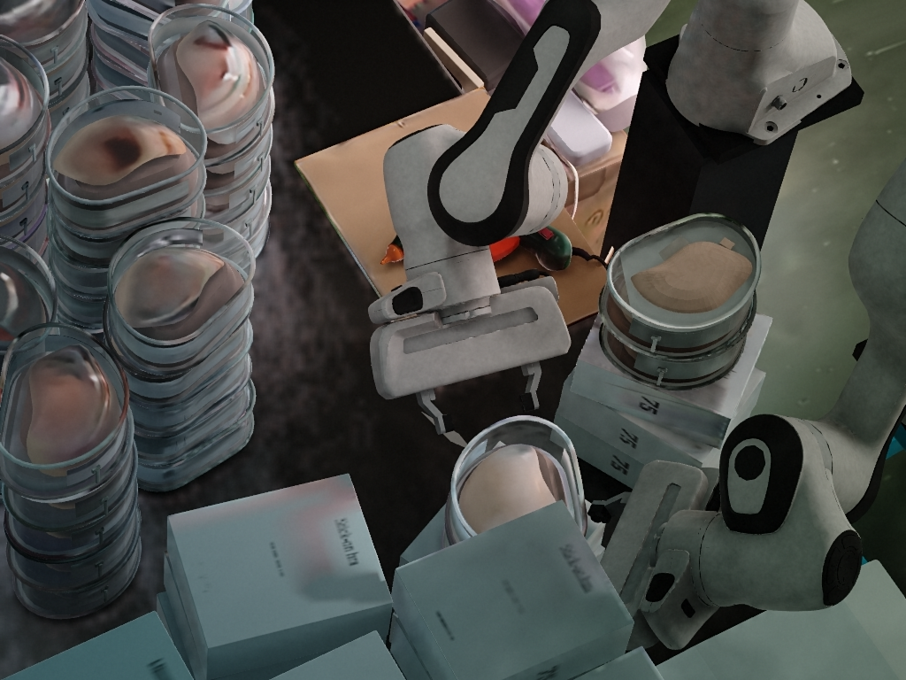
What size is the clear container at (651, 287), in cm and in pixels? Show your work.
Physical span ≈ 15.6 cm
Edges: (661, 359), (697, 213)
Apparent span = √((697 - 661)² + (359 - 213)²) = 150 px
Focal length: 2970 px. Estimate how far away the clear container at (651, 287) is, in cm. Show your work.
Depth = focal length · physical span / apparent span = 2970 · 15.6 / 150 = 308.9 cm
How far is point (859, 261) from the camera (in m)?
2.67
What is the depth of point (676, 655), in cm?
307.0
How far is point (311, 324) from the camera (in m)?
3.31
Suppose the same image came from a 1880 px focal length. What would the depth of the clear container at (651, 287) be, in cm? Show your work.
Depth = focal length · physical span / apparent span = 1880 · 15.6 / 150 = 195.5 cm
